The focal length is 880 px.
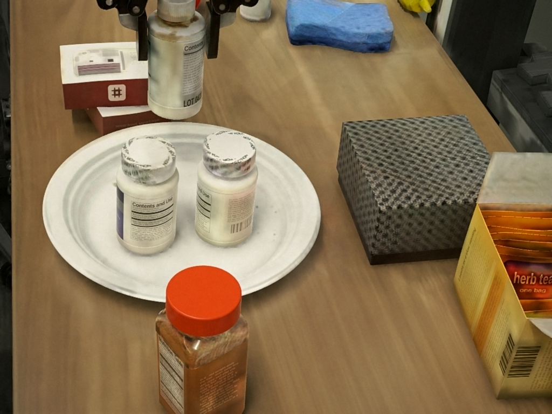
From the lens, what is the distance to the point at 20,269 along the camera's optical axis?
0.654 metres

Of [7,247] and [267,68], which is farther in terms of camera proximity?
[7,247]

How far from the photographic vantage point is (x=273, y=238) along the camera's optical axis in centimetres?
69.9

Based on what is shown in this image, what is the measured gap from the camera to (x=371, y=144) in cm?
70.4

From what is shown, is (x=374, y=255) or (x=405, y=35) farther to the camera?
(x=405, y=35)

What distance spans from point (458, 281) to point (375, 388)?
0.118m

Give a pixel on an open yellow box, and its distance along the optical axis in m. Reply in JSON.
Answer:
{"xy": [482, 292], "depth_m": 0.613}

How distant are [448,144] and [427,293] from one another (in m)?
0.127

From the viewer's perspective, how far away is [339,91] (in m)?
0.876

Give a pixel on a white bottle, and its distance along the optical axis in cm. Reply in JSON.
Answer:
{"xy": [177, 78], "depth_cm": 64.0}

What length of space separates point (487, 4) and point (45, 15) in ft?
1.579

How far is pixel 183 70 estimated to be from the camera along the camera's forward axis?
636 mm

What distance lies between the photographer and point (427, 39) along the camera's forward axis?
0.974 meters

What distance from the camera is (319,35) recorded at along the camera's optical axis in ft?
3.074

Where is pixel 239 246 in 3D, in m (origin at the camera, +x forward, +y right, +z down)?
(0.688, -0.029, 0.031)

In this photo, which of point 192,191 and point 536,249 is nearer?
point 536,249

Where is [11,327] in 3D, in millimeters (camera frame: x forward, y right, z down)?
(1982, -600, 273)

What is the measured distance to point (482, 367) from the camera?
0.615 meters

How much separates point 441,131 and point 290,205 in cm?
14.0
